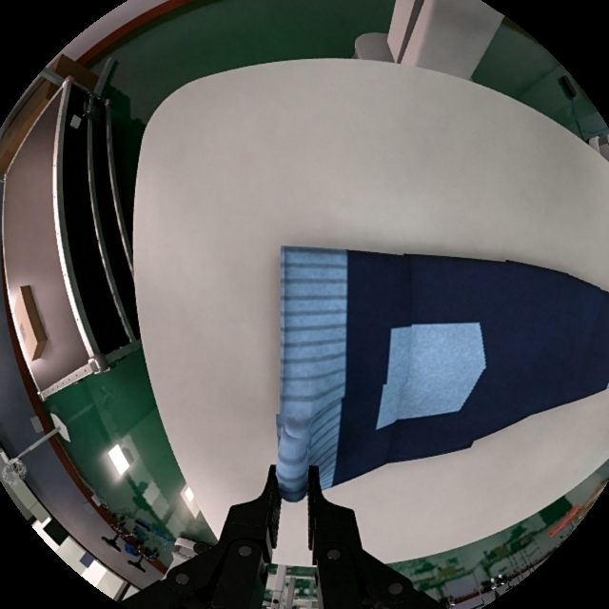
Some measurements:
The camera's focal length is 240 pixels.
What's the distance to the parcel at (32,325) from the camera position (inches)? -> 18.6 inches.
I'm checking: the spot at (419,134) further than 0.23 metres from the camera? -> No.
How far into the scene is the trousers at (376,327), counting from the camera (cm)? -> 12.3 centimetres.
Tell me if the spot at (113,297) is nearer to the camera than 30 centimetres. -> No.
